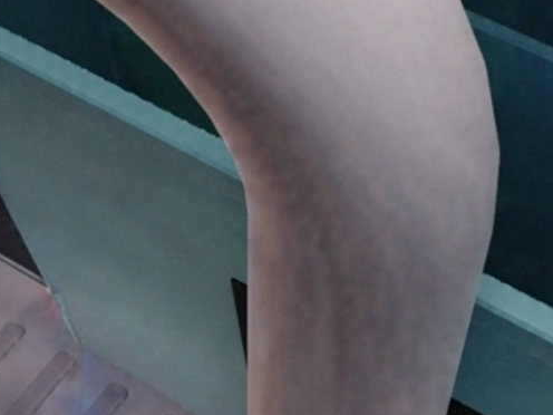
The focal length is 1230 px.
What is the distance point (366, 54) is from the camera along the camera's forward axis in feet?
0.340

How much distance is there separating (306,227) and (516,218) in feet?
0.335

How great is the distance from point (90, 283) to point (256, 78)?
0.148 m

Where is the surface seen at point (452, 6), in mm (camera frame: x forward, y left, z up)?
(110, -16, 18)

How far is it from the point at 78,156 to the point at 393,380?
0.279 ft

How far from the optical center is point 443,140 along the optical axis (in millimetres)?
110

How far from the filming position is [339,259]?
0.118 m

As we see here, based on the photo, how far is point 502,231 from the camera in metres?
0.215

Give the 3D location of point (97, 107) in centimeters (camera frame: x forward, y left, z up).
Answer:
(17.7, 2.5, 1.4)

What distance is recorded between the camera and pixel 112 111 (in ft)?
0.576

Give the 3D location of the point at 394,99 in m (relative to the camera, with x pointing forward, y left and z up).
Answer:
(0.106, -0.010, 0.009)

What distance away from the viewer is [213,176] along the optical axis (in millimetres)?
172

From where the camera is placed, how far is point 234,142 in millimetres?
113

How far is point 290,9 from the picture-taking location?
101 mm

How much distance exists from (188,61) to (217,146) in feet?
0.210

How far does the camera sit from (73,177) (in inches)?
8.25
